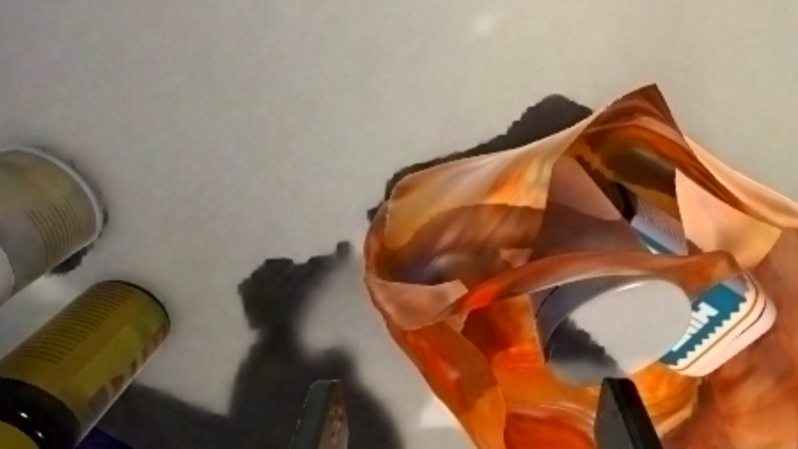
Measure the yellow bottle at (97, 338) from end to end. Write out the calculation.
Actual size ≈ 9.0 cm
Edge pixels: (11, 425), (146, 290)
Apparent size = √((146 − 11)² + (425 − 290)²) = 191 px
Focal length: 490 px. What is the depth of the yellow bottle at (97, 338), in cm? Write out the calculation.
Depth = focal length × actual size ÷ apparent size = 490 × 9.0 ÷ 191 = 23.1 cm
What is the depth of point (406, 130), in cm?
23.0
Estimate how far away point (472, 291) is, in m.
0.099
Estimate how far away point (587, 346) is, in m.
0.131
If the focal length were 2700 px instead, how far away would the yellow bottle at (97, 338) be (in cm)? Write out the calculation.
Depth = focal length × actual size ÷ apparent size = 2700 × 9.0 ÷ 191 = 127.2 cm
